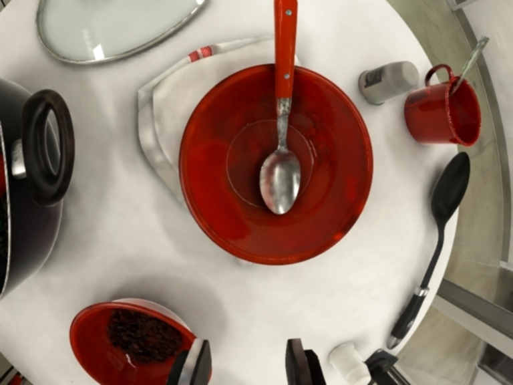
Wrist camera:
(1) side-to-side offset of point (280, 144) from fingertips
Use meters.
Solution: Maybe 0.025 metres right.
(2) What's the remaining forward stroke to the black serving spoon at (454, 180), in meters?
Solution: Approximately 0.197 metres.
(3) how far the red mug at (442, 113) from gripper fingers
Use meters.
Solution: 0.292 metres.
(4) What is the red bowl at (101, 368)'s position relative to the fingertips, in the tool frame, in meters?
Solution: Should be 0.187 metres left, 0.150 metres down and 0.074 metres forward.
